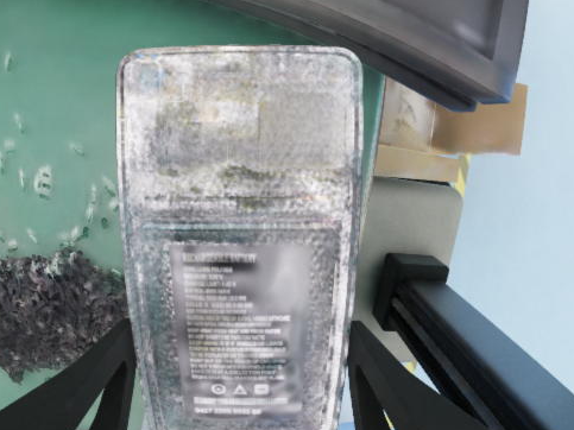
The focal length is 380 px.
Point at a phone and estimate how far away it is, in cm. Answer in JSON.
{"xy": [202, 260], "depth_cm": 11.4}
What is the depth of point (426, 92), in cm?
21.7
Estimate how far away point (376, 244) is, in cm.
79.6
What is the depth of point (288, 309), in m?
0.116
